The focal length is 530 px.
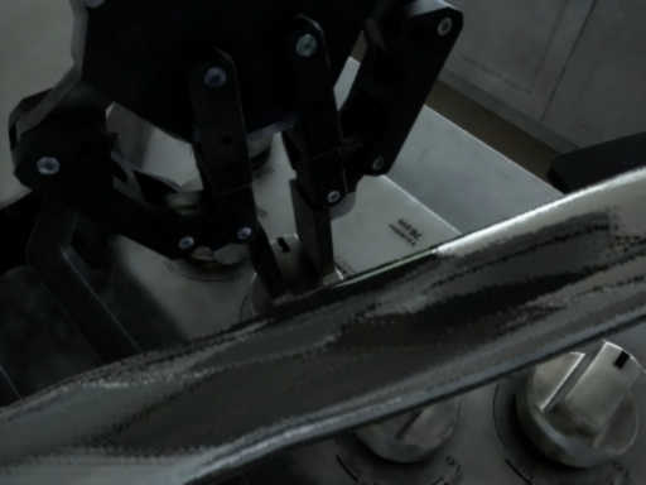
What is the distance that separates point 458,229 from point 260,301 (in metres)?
0.128

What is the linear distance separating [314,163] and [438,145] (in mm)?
180

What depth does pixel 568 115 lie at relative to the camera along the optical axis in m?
1.412

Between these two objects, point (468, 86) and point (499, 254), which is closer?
point (499, 254)

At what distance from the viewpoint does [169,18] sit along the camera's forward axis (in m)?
0.125

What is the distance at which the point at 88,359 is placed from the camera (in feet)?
0.884

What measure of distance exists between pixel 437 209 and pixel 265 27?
0.612 feet

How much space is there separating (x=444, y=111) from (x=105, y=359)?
1.660 meters

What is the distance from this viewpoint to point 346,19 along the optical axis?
14.7cm

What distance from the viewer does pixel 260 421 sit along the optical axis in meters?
0.076

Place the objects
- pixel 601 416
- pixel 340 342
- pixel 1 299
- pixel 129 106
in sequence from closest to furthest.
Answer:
pixel 340 342
pixel 129 106
pixel 601 416
pixel 1 299

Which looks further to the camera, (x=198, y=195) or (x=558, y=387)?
(x=558, y=387)

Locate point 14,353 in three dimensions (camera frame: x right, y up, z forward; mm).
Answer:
(-159, -57, 271)

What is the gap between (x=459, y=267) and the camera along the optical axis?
0.083 metres

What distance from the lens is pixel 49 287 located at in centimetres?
21.9

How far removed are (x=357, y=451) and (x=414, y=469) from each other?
23 millimetres

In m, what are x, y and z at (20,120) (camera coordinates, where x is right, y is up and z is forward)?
(-0.078, 0.032, 0.137)

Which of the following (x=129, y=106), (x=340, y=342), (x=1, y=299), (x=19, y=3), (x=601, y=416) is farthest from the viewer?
(x=19, y=3)

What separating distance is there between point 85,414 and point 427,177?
10.31 inches

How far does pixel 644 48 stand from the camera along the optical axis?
3.870 ft

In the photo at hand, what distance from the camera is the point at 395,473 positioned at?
206 millimetres

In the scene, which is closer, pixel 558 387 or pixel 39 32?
pixel 558 387

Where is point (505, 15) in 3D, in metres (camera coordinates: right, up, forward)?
(0.480, 0.596, 1.387)
